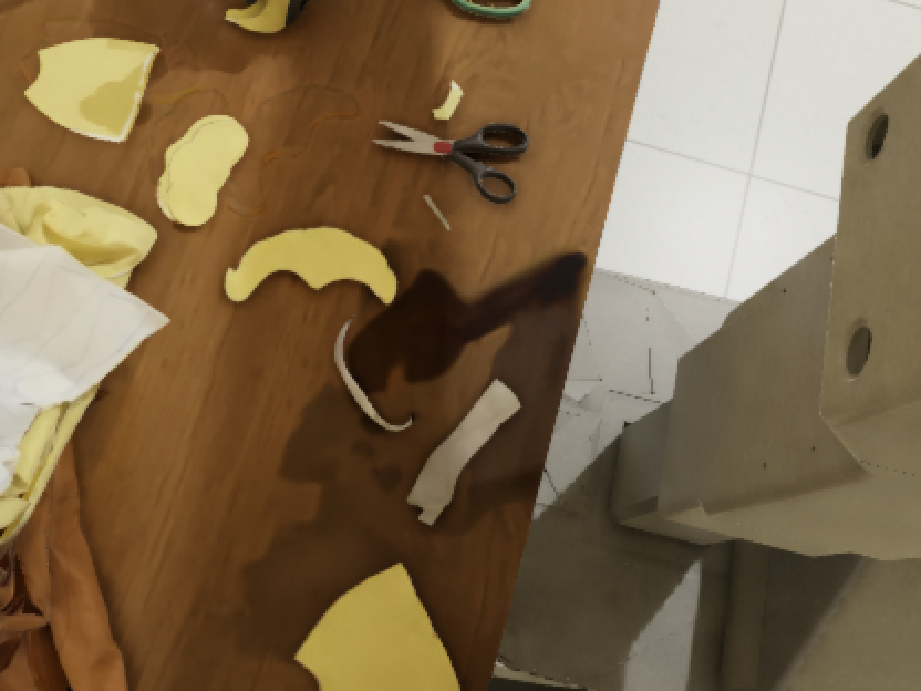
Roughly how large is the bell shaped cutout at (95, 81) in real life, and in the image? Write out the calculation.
Real span ≈ 9.6 cm
Endpoints: (40, 63), (141, 97)
Apparent span = √((141 - 40)² + (97 - 63)²) = 107 px
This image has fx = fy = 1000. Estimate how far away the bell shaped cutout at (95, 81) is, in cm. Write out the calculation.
Distance from the camera = focal length × real span / apparent span = 1000 × 9.6 / 107 = 89.7 cm
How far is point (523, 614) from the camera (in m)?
1.147
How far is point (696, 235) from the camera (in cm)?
156.6
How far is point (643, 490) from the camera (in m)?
1.072
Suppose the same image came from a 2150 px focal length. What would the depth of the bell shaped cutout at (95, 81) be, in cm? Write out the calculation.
Distance from the camera = focal length × real span / apparent span = 2150 × 9.6 / 107 = 192.9 cm
